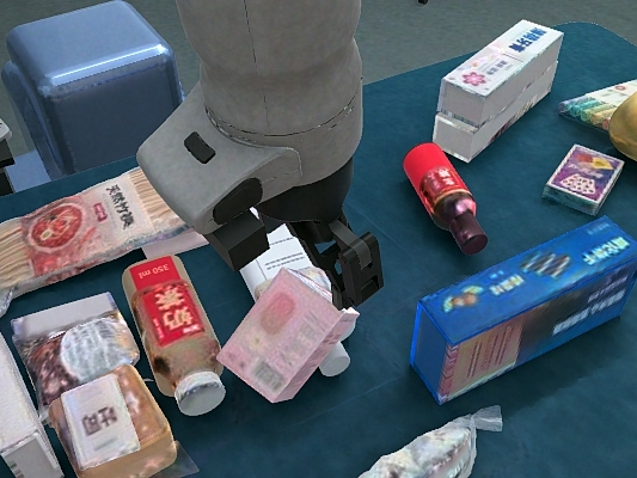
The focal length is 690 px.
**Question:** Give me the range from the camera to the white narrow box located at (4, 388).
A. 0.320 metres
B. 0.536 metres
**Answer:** B. 0.536 metres

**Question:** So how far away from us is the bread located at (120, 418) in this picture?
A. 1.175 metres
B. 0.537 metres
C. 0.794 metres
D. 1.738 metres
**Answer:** B. 0.537 metres

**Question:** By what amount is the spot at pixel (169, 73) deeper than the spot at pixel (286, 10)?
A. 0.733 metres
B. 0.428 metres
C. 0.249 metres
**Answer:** A. 0.733 metres

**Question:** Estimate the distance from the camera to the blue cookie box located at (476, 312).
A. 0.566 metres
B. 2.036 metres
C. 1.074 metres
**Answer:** A. 0.566 metres

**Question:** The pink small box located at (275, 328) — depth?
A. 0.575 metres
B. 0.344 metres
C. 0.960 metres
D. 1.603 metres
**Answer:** A. 0.575 metres

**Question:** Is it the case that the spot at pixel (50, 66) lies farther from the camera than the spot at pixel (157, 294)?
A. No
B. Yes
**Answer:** B. Yes

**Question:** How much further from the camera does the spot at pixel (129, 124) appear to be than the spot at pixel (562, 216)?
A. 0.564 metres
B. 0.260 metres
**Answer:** B. 0.260 metres

